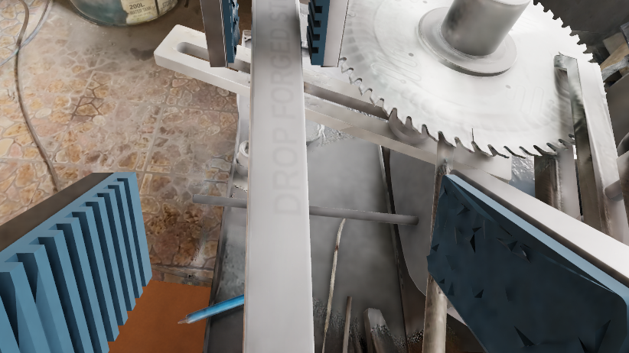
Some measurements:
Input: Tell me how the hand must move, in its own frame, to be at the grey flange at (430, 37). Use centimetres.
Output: 11.0cm to the right; 4.8cm up; 21.9cm forward
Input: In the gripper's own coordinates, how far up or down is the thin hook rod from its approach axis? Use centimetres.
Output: 19.2cm down
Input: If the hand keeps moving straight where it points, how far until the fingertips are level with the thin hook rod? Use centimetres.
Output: 35.6cm
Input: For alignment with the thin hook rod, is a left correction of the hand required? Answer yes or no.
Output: no
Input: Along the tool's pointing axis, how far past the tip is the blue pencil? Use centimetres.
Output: 25.7cm
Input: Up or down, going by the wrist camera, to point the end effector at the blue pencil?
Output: down
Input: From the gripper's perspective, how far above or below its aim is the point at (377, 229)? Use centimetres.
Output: 18.9cm down
